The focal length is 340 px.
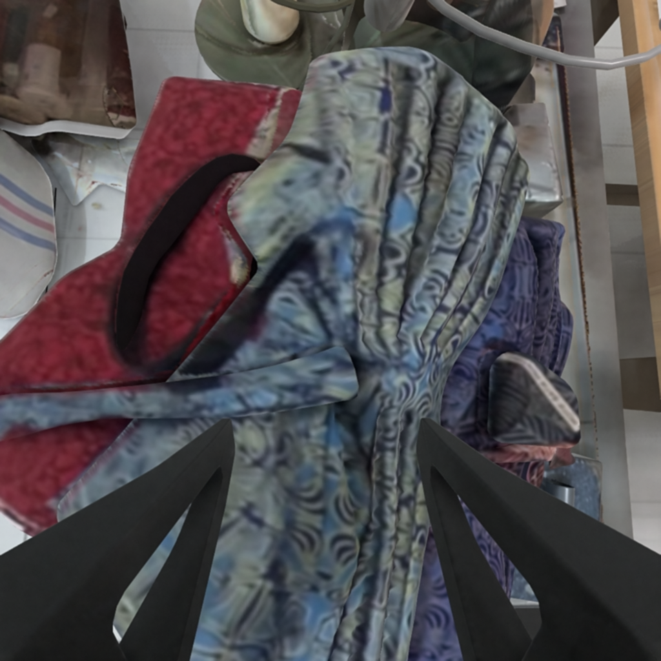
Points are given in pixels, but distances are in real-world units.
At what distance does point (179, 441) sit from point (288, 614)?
0.076m

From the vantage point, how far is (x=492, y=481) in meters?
0.071

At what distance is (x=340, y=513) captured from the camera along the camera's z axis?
0.419 feet

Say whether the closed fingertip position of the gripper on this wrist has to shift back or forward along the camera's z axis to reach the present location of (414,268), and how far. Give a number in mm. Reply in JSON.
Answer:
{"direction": "forward", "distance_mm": 34}

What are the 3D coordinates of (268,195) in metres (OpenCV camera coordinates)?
(-0.028, -0.061, 0.157)

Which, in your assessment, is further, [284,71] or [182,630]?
[284,71]

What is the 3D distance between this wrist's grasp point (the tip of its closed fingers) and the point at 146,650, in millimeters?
65

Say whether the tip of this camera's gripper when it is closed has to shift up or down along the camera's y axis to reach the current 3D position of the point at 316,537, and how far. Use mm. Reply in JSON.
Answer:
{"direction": "down", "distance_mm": 41}

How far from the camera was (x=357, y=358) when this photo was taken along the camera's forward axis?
0.454 feet

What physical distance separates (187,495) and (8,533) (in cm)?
138.1

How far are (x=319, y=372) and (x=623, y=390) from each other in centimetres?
45.1

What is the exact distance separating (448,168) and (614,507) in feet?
1.439

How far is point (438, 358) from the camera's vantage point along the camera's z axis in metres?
0.152

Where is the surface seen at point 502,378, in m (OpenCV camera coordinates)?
(0.090, 0.025, 0.180)

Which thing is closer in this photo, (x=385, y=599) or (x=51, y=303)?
(x=385, y=599)

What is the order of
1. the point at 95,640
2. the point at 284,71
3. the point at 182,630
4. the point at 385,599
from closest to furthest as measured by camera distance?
the point at 95,640 < the point at 182,630 < the point at 385,599 < the point at 284,71

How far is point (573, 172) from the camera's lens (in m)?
0.436

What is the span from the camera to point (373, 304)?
0.145m

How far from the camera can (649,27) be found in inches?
13.83

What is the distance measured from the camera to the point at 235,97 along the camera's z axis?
20.5 cm

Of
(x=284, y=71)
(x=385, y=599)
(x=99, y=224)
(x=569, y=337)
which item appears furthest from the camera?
(x=99, y=224)

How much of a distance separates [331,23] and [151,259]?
25.8cm

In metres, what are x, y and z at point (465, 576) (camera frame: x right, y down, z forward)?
(0.033, 0.061, 0.085)

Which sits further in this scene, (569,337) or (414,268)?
(569,337)

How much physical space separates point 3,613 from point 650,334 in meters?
1.512

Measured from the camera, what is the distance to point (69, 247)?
1.108 m

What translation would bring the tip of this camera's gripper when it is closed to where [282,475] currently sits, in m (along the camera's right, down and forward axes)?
(-0.017, 0.021, 0.018)
